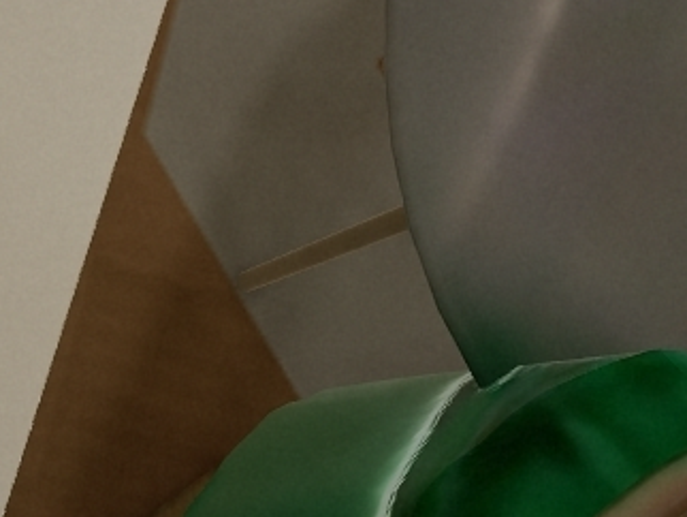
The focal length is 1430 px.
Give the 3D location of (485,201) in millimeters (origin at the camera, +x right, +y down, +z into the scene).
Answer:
(45, -18, 465)

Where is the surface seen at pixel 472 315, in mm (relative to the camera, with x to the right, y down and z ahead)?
(38, 17, 439)

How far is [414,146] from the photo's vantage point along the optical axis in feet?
1.503

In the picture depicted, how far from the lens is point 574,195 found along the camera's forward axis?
49.0 cm

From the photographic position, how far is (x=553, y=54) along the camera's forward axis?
512 millimetres

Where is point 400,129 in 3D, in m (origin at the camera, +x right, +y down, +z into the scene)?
(0.018, -0.041, 0.459)

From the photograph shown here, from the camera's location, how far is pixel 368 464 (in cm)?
44.7

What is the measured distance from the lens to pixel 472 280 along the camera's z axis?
17.56 inches

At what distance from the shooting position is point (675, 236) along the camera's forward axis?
51.0 centimetres

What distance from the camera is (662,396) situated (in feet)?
1.294

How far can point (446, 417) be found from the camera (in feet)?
1.393

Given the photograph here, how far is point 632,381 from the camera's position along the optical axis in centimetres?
38.6
